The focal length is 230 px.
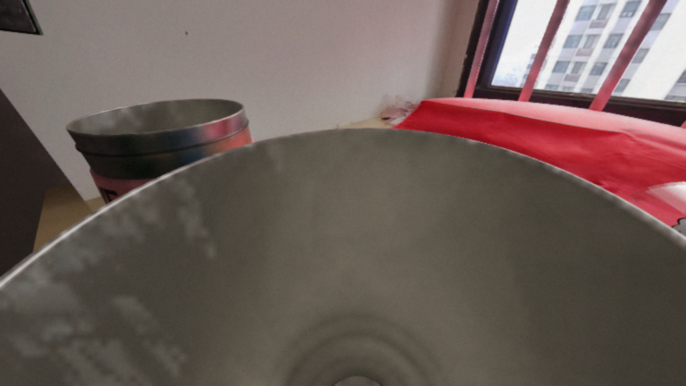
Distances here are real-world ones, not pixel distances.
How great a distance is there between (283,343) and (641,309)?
0.349 feet

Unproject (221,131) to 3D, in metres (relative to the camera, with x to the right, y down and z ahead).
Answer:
(-0.060, -0.030, 0.110)

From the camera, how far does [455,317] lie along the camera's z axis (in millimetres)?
73

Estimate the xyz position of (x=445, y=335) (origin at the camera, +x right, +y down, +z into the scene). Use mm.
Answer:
(37, 52, 82)

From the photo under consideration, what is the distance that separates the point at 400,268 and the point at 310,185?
47mm

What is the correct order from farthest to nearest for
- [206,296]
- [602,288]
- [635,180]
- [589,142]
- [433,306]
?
[589,142]
[635,180]
[433,306]
[206,296]
[602,288]

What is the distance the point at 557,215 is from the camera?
0.04m

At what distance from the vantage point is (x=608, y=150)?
0.31 meters

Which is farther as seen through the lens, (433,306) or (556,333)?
(433,306)

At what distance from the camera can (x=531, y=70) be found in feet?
1.74

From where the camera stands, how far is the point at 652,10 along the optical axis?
39.3cm

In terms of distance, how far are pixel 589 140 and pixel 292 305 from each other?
464mm

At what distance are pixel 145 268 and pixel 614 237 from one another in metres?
0.07

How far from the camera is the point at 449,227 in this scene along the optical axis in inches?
2.42

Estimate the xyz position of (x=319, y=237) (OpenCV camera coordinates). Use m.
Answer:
(-0.009, 0.016, 0.082)

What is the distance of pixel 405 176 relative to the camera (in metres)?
0.06

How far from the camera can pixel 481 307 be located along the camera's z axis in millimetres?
61

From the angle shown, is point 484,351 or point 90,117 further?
point 90,117

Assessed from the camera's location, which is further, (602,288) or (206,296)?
(206,296)

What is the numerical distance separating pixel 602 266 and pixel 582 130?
477mm

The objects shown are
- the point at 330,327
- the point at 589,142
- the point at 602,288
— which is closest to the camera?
the point at 602,288

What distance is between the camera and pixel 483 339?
6.2 cm

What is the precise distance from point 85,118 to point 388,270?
0.17 m
